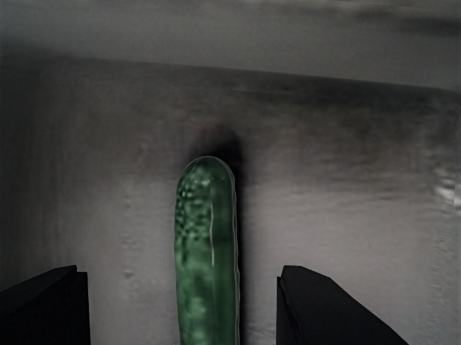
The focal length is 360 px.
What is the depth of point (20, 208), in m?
0.110
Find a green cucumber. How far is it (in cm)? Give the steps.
Position in the image: (205, 212)
Opposite edges: (174, 252), (237, 249)
Size in pixels = sqrt((237 - 174)**2 + (252 - 249)**2) = 63 px
True size ~ 1.9 cm
Distance from the camera = focal length * true size / size in pixels = 360 * 1.9 / 63 = 10.9 cm
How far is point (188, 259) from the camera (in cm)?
10.3
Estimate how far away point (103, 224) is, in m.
0.121
